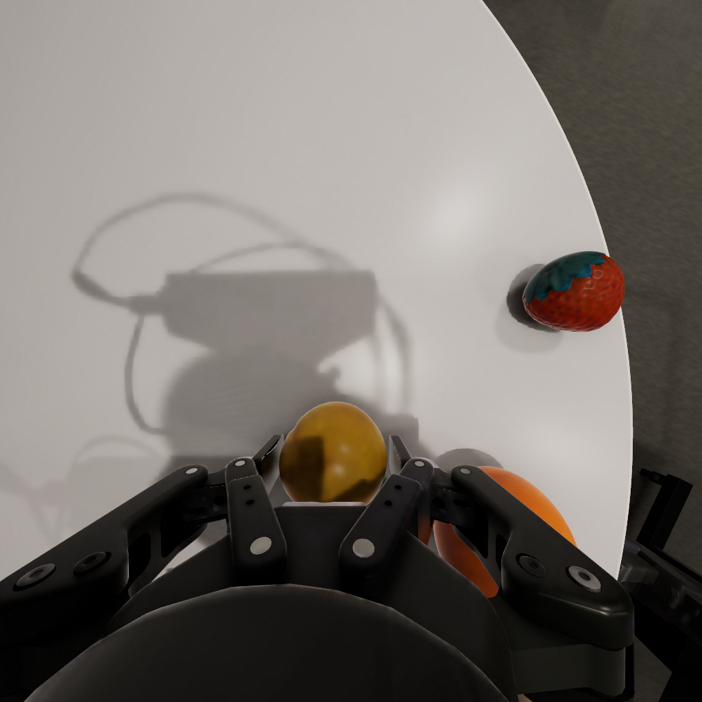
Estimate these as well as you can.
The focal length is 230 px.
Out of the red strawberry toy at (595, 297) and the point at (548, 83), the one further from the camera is the point at (548, 83).
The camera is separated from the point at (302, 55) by 159 mm.
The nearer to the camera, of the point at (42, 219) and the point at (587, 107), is the point at (42, 219).
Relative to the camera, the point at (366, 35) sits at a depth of 159 mm.
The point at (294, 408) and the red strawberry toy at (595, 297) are 190 mm apart.
